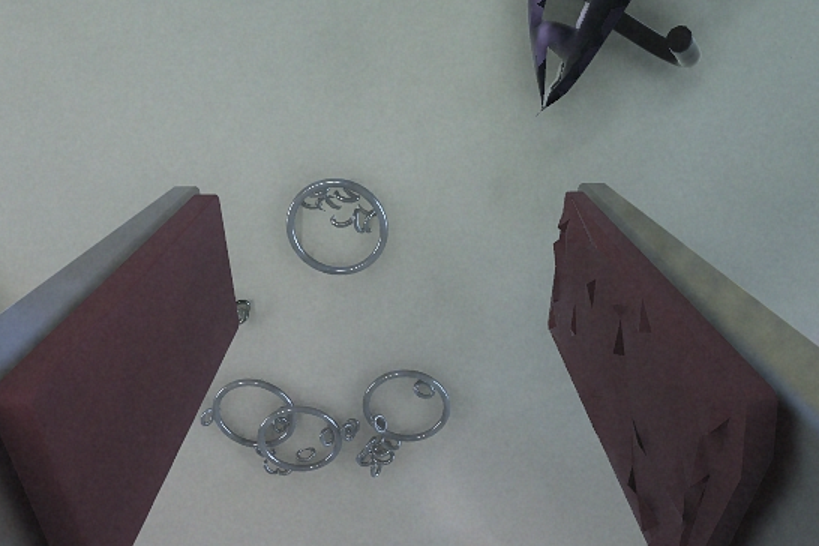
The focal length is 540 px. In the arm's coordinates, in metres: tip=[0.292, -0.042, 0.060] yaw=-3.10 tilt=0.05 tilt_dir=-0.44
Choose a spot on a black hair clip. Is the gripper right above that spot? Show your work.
Black hair clip: pixel (558, 38)
Spot straight below the gripper: (403, 161)
Error right in the picture: about 0.027 m
Error up in the picture: about 0.028 m
Picture right, in the arm's axes = (cos(yaw), sin(yaw)) = (cos(-3.10), sin(-3.10)) = (-0.999, -0.042)
Picture up, in the arm's axes = (-sin(yaw), cos(yaw)) = (0.042, -0.999)
Move = error right * picture right + error up * picture up = 0.027 * (-0.999, -0.042) + 0.028 * (0.042, -0.999) = (-0.026, -0.029) m
Target = tip + move = (0.292, -0.042) + (-0.026, -0.029) = (0.266, -0.071) m
Distance to move = sqrt((-0.026)^2 + (-0.029)^2) = 0.039 m
Lined up (within 0.02 m)? 0.039 >= 0.02, so no
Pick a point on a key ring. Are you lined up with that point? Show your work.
Key ring: pixel (380, 246)
Spot straight below the gripper: (403, 161)
Error right in the picture: about -0.006 m
Error up in the picture: about -0.022 m
Picture right, in the arm's axes = (cos(yaw), sin(yaw)) = (cos(-3.10), sin(-3.10)) = (-0.999, -0.042)
Picture up, in the arm's axes = (-sin(yaw), cos(yaw)) = (0.042, -0.999)
Move = error right * picture right + error up * picture up = -0.006 * (-0.999, -0.042) + (-0.022) * (0.042, -0.999) = (0.005, 0.022) m
Target = tip + move = (0.292, -0.042) + (0.005, 0.022) = (0.297, -0.020) m
Distance to move = sqrt(0.005^2 + 0.022^2) = 0.023 m
Lined up (within 0.02 m)? 0.023 >= 0.02, so no
